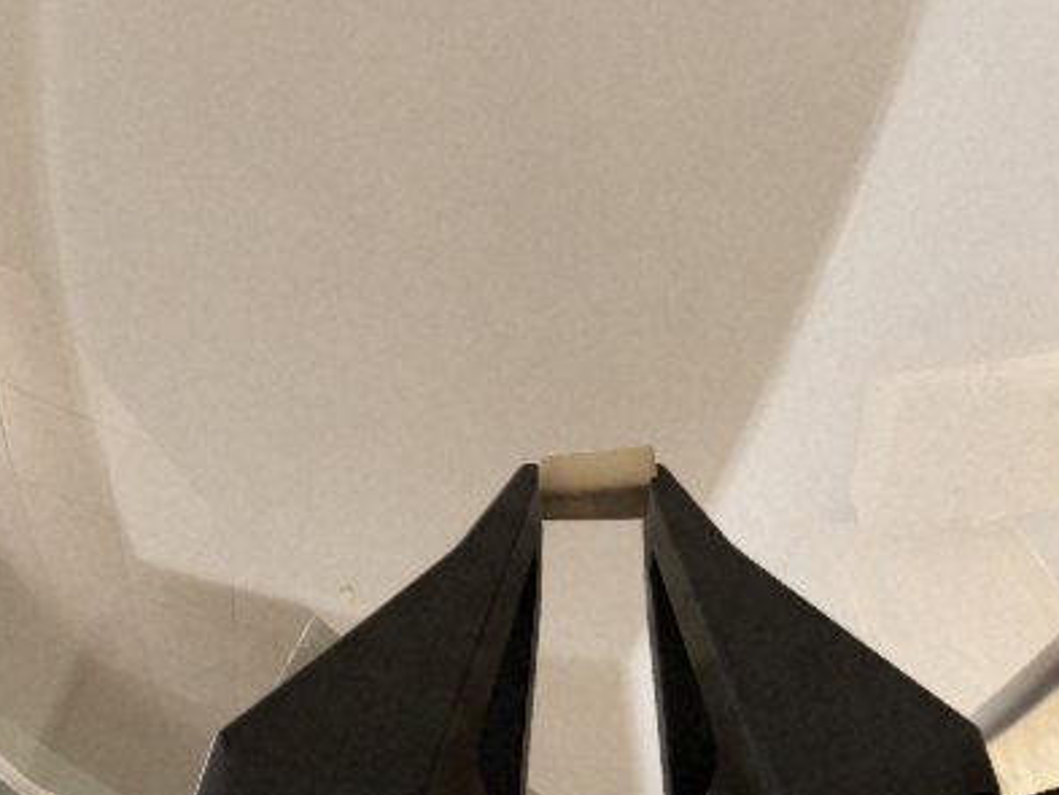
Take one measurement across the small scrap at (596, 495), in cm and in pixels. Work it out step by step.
Physical size ≈ 1.2 cm
Opposite edges: (596, 450), (596, 520)
Size in the image = 520 − 450 = 70 px
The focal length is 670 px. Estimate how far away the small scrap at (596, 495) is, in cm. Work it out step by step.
Depth = focal length × physical size ÷ size in the image = 670 × 1.2 ÷ 70 = 11.5 cm
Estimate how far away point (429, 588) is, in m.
0.069
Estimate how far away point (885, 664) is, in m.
0.052
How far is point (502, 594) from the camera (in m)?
0.072
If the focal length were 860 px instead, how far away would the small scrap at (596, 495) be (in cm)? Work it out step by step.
Depth = focal length × physical size ÷ size in the image = 860 × 1.2 ÷ 70 = 14.7 cm
